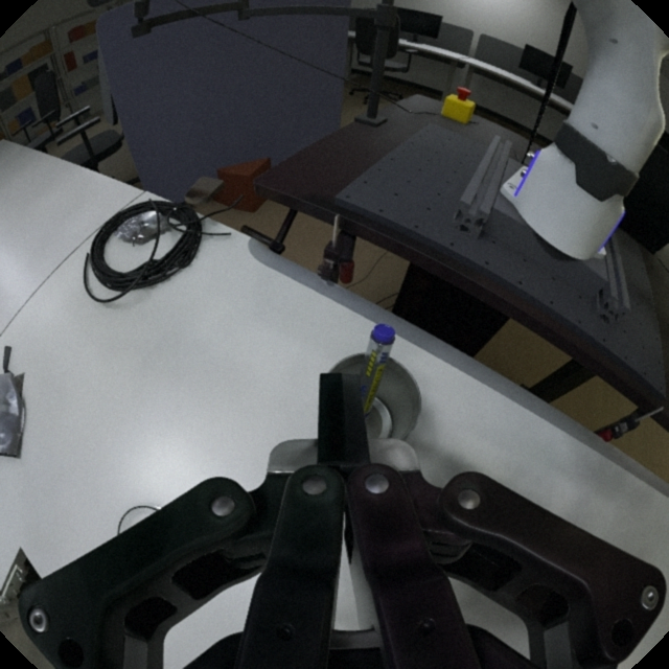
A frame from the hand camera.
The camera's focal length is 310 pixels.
Quick check: how far is the small plastic bag near (137, 223) from the emergency stop box near (453, 109)?
Options: 167.7 in | 54.3 in | 30.9 in | 95.4 in
=> 30.9 in
what is distance of the emergency stop box near (453, 109) to the camera
Options: 47.9 in | 24.2 in | 95.0 in | 12.2 in
=> 24.2 in
The marker pen near (378, 345) closer than 20 in to the lens?
Options: No | Yes
=> Yes
Pick the nearer of the small plastic bag near (137, 223) and pixel (599, 443).
Options: pixel (599, 443) | the small plastic bag near (137, 223)
=> pixel (599, 443)
How far away does pixel (576, 455) sit from the point where this was shot?
Options: 5.5 in | 2.5 in | 12.0 in | 26.3 in
=> 12.0 in
